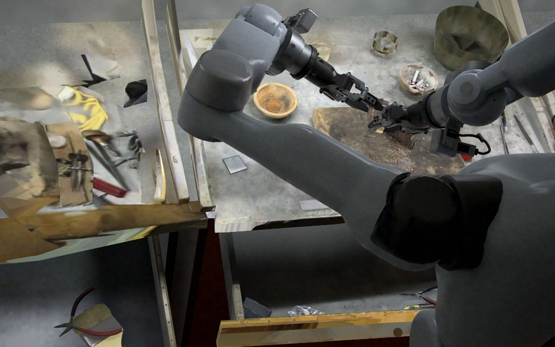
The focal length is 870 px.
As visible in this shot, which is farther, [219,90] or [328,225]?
[328,225]

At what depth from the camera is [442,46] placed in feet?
6.772

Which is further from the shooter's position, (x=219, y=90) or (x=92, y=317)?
(x=92, y=317)

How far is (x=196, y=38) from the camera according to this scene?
200.1 centimetres

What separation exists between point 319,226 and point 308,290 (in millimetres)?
178

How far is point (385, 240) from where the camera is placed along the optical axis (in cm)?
119.0

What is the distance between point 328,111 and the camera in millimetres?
1908

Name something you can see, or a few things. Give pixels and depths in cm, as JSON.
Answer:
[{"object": "olive-grey pot", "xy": [469, 25], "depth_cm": 216.9}, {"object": "flat grey square", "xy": [235, 164], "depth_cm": 180.4}, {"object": "cream-yellow bowl", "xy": [273, 94], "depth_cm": 193.2}, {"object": "small glass pot", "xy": [385, 42], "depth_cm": 212.0}]

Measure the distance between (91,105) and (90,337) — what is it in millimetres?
482

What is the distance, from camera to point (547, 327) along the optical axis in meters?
1.315

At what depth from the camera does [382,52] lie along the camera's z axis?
207.5 cm

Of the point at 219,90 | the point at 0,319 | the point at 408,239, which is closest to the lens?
the point at 408,239

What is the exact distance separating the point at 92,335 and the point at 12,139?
1.383 feet

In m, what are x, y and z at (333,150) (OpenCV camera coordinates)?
(0.078, -0.032, 1.203)

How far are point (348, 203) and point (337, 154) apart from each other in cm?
7.1

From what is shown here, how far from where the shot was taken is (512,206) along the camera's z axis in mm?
1154

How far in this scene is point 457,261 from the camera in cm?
116.9

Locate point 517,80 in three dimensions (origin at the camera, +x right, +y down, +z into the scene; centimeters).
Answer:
(38.3, -14.8, 138.1)
